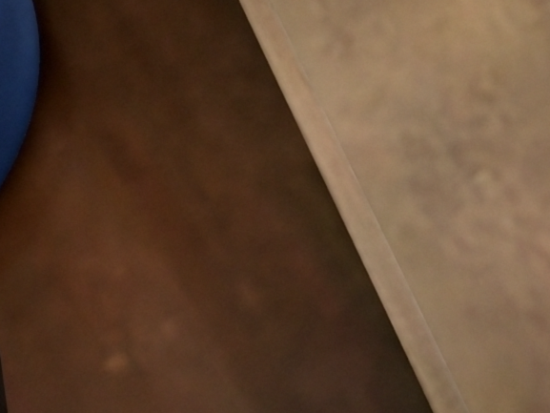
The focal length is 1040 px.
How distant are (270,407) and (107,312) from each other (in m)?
0.037

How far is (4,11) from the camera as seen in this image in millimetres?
196

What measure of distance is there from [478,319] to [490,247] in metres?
0.014

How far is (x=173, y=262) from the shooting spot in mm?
203

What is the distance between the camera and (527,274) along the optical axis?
19.1 cm

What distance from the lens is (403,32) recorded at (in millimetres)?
209

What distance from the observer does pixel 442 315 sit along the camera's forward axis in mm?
190

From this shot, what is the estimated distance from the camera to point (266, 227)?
0.671ft

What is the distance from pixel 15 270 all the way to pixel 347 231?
0.214 ft

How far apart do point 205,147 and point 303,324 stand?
0.137 feet

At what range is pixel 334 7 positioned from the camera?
0.212 m

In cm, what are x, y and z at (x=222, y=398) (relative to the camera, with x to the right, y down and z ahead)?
(-1.0, 3.6, 19.4)

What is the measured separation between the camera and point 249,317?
19.9 centimetres

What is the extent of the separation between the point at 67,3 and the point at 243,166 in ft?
0.175

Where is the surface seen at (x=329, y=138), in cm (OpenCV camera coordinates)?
(1.1, -1.3, 20.3)

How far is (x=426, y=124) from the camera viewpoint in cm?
20.2

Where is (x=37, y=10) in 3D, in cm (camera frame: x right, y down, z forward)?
(-5.0, -4.1, 22.3)

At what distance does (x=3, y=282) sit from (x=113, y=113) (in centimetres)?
4.1
